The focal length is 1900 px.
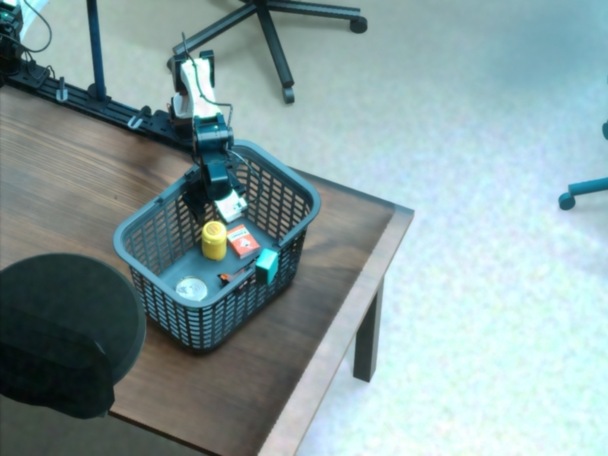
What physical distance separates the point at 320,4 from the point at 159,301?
1.882 meters

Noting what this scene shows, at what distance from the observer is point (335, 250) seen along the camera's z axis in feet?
14.938

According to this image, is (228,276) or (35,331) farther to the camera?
(228,276)

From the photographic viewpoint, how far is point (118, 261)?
4.521 metres

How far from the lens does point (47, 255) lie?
279.5cm

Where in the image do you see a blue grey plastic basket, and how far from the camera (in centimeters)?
(183, 325), 425.2 centimeters

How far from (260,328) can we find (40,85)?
2.941 ft

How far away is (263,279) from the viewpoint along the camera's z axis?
3614 mm

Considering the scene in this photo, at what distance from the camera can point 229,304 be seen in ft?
13.913

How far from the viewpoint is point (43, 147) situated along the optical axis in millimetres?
4724

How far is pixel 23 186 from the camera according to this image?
15.253ft

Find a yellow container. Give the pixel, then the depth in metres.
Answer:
(213, 233), 4.425 metres

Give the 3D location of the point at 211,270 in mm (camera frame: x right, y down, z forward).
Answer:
(-219, 100, 4479)

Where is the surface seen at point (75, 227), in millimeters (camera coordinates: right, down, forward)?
(-550, -1, 4578)

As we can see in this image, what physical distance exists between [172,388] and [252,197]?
57.5cm

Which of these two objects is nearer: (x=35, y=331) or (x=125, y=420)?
(x=35, y=331)

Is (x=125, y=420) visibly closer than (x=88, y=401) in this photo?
No

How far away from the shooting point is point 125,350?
8.852 feet

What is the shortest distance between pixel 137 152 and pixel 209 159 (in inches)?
23.79
